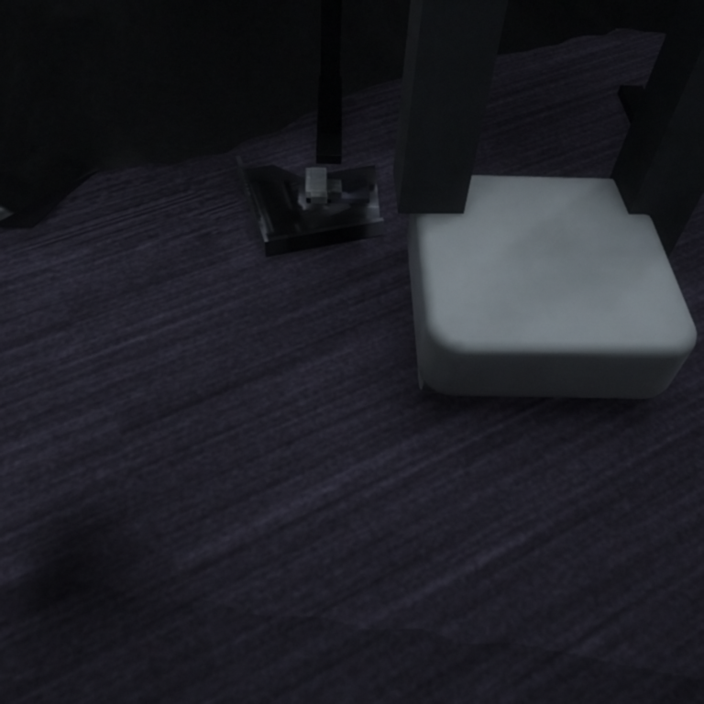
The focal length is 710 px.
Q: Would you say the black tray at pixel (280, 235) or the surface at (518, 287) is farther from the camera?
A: The black tray at pixel (280, 235).
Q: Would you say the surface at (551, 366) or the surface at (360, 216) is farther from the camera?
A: The surface at (360, 216).
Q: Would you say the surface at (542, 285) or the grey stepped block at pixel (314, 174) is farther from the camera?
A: The grey stepped block at pixel (314, 174).
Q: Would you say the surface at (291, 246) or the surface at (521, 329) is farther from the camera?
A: The surface at (291, 246).
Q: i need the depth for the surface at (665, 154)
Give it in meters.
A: 1.4 metres.
